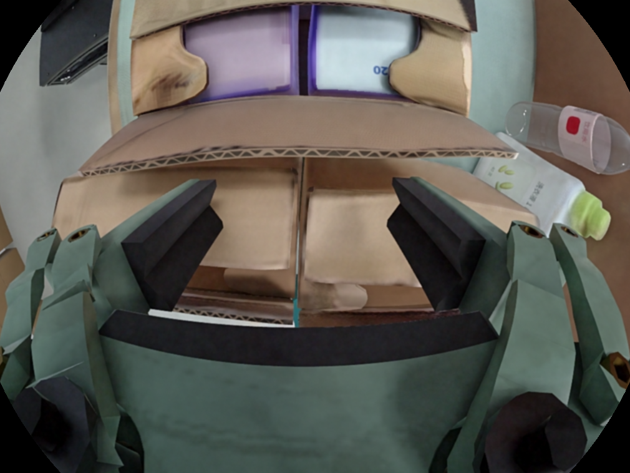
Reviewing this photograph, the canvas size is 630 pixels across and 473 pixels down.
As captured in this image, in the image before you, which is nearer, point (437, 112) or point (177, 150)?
point (177, 150)

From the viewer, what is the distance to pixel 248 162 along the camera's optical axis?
0.463 ft

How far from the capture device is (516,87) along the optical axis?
207 mm

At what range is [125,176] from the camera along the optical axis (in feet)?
0.395

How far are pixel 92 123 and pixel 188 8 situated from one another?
109.3 centimetres

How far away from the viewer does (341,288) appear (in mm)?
177

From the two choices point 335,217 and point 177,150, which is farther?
point 335,217

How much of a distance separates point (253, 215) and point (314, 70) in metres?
0.094

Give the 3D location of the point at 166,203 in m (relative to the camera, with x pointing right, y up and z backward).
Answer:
(-0.046, 0.010, -0.064)

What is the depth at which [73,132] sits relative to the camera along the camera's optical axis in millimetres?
616

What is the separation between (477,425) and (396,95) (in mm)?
159

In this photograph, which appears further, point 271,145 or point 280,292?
point 280,292

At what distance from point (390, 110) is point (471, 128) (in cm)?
4.5

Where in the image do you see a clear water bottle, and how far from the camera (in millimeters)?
(537,123), 174 millimeters

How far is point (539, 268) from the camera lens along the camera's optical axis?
26mm

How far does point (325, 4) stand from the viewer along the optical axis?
0.266 ft

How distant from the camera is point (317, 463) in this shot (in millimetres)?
12

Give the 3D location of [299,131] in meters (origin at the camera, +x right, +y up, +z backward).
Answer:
(-0.006, 0.041, -0.088)
